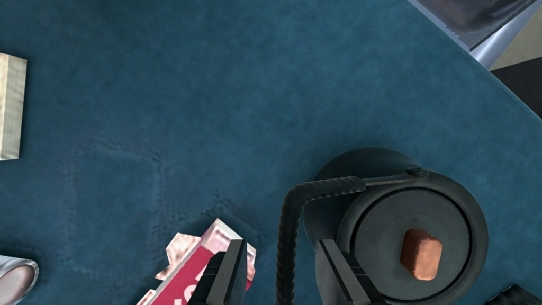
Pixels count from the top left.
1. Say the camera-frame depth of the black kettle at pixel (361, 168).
11.7 centimeters
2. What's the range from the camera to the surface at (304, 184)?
7.8 centimeters
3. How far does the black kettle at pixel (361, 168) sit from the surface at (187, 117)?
12.9 centimeters
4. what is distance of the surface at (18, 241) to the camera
16.8 centimeters
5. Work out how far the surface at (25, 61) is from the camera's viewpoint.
15.2 centimeters
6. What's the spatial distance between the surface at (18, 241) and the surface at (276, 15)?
27.5 centimeters
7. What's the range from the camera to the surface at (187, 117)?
15.9 centimeters
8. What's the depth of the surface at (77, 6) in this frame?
15.1 centimeters
